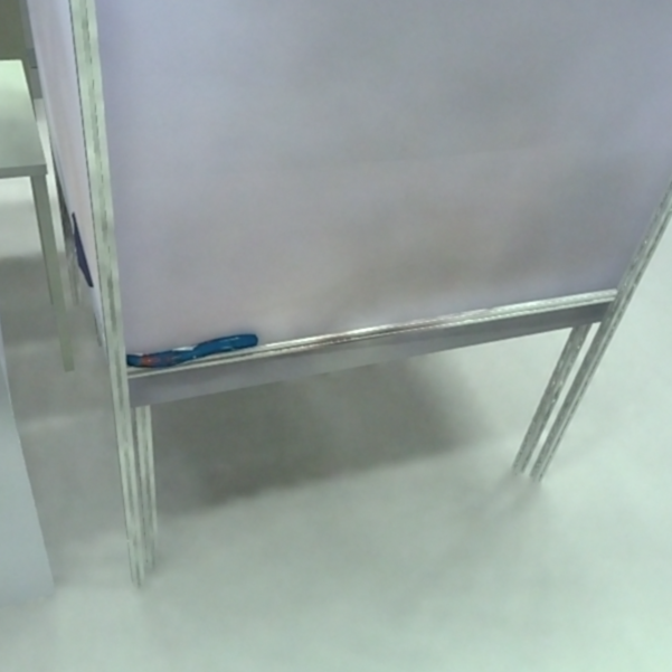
point column 585, row 360 observed depth ... 6.8 feet
estimated depth of point column 278, row 456 ... 7.7 feet
more distant: point column 91, row 443 or point column 599, row 148 ... Point column 91, row 443
